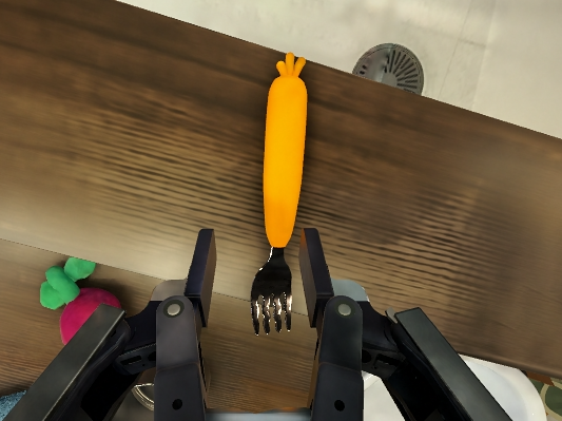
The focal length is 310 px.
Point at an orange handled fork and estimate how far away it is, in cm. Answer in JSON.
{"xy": [278, 132], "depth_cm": 15.3}
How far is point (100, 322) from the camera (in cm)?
9.5
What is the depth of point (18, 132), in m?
0.167
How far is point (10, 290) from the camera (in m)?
0.325
